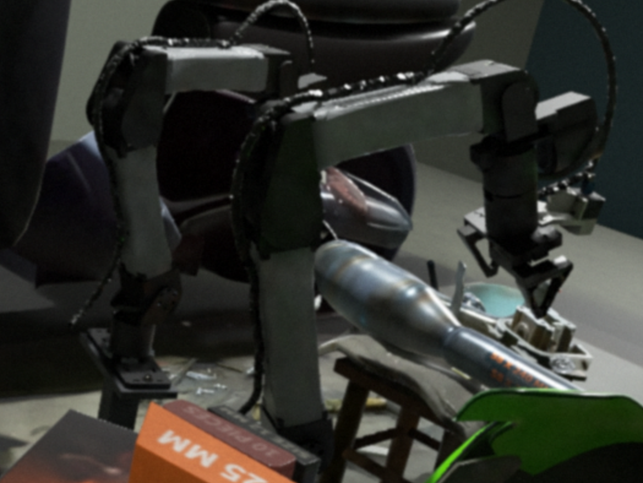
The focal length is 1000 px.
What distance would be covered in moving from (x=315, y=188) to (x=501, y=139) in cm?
20.6

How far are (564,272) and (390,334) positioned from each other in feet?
1.032

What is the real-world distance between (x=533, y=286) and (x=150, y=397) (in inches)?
23.05

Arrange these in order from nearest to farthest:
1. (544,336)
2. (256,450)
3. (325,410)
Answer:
(256,450) → (325,410) → (544,336)

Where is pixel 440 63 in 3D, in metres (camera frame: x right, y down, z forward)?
(0.267, -0.400, 2.294)

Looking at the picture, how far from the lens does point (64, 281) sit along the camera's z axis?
5.515ft

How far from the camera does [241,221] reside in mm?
1007

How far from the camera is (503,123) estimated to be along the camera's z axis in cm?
99.8

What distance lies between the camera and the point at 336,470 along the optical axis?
4.598 ft

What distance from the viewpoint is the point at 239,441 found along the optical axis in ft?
2.162

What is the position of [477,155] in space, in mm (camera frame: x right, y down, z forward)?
(158, -87, 1030)

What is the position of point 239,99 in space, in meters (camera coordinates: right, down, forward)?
(-0.141, -0.242, 1.741)

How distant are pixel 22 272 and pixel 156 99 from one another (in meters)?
0.505

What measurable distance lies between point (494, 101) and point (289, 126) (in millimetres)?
214

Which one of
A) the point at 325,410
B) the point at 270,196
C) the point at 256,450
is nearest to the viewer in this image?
the point at 256,450

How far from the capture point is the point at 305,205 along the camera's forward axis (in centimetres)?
94.4

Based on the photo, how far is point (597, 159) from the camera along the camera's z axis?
1.127 metres

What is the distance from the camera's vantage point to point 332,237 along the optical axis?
2.043 meters

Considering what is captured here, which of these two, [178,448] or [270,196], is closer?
[178,448]

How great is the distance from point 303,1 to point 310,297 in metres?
1.007

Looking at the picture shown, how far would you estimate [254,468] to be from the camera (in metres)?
0.595

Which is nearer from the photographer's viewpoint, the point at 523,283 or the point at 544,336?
the point at 523,283
